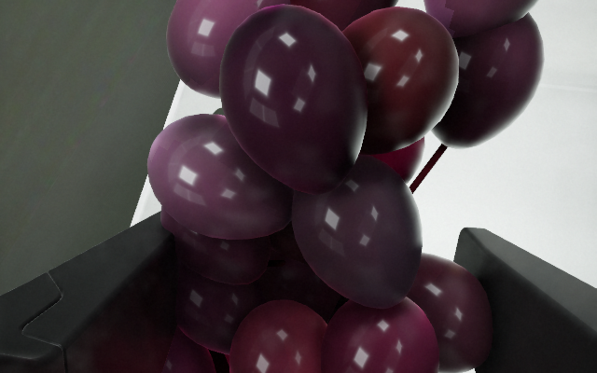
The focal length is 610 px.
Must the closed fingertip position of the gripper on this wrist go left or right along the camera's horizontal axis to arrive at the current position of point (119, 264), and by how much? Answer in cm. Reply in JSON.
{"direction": "left", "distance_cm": 2.6}

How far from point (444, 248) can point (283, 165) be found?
22.1cm

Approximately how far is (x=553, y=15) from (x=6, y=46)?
0.860 meters

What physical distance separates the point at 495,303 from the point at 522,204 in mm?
184

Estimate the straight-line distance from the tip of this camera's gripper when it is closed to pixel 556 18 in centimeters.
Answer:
17.2

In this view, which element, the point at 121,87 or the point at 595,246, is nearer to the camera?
the point at 595,246

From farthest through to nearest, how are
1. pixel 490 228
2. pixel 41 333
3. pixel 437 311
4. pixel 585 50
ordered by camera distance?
1. pixel 490 228
2. pixel 585 50
3. pixel 437 311
4. pixel 41 333

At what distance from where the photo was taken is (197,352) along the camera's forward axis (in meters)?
0.106

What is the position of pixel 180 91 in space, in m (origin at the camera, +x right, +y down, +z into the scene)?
(-0.049, -0.039, 0.250)

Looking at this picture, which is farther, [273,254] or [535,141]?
[535,141]

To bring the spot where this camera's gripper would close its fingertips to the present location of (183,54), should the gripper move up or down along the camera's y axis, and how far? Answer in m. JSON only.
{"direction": "up", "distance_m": 0.029}

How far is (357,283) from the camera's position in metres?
0.078

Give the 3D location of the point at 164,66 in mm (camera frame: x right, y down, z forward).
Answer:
(-249, -223, 1126)

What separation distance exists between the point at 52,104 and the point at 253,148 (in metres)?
1.023

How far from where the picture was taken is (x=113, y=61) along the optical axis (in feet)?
3.413

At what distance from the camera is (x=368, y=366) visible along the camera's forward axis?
0.082 m

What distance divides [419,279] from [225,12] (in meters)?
0.049

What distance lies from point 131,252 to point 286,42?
0.039m

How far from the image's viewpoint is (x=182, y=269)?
0.099 metres

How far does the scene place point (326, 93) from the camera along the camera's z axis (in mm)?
63

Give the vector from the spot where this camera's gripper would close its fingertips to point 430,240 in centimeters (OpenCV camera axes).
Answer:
(5.8, 1.4, 16.7)

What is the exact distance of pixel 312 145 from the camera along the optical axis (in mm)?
64

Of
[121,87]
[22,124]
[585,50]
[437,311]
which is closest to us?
[437,311]

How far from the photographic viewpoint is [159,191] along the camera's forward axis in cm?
8.1

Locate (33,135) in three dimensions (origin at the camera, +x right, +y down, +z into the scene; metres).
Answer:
(-0.439, -0.084, 1.002)

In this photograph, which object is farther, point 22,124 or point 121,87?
point 121,87

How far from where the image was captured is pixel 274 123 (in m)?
0.063
